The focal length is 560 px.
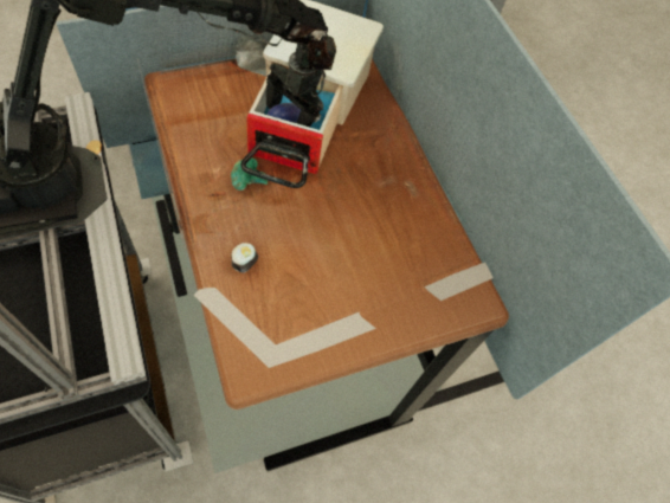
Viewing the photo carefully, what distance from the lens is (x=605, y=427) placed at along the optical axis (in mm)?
1398

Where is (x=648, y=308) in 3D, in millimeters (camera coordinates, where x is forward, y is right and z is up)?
(543, 298, -54)

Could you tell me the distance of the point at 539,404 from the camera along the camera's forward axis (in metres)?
1.41

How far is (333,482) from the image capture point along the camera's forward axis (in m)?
1.27

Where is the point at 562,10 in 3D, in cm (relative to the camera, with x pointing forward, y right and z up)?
(219.9, 89.0, 94.5)

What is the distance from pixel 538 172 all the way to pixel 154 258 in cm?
111.8

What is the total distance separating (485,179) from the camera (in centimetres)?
75.7

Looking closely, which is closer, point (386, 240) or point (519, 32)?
point (386, 240)

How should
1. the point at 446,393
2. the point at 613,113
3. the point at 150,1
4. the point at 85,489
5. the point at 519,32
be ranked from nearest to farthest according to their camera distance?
the point at 150,1, the point at 85,489, the point at 446,393, the point at 613,113, the point at 519,32

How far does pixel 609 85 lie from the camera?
2.01 metres

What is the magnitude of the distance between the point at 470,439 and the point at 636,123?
4.164ft

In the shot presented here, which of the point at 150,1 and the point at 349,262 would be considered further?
the point at 349,262

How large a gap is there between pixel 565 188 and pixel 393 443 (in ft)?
2.92

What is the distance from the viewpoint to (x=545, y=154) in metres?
0.63

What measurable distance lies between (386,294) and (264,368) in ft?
0.64

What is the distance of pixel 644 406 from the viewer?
4.708 ft

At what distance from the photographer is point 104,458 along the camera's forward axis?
103.2 cm
